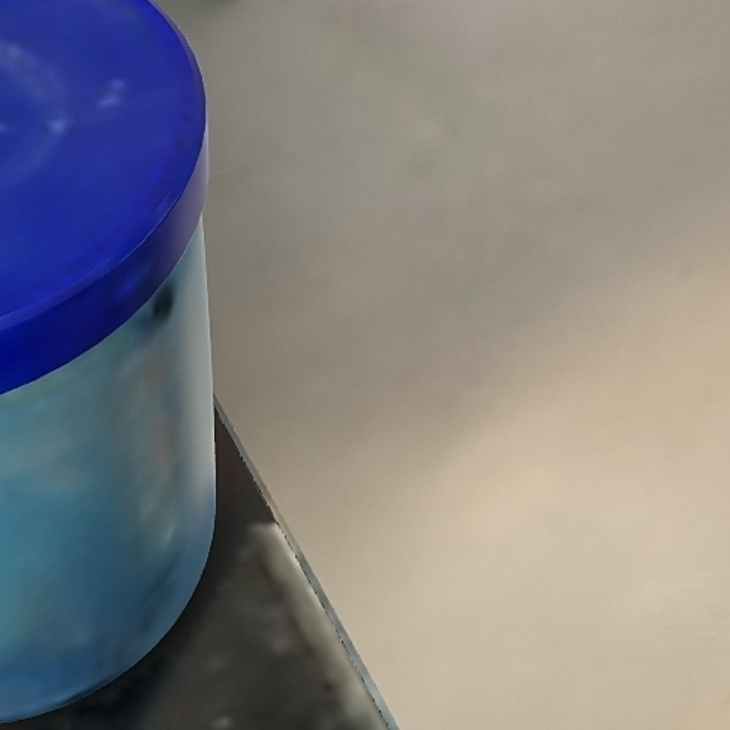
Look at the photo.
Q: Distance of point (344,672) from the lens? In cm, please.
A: 38.3 cm
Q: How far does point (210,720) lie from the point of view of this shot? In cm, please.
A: 37.4 cm
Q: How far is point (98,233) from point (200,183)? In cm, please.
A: 2.8 cm
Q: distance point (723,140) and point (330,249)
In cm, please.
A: 15.1 cm
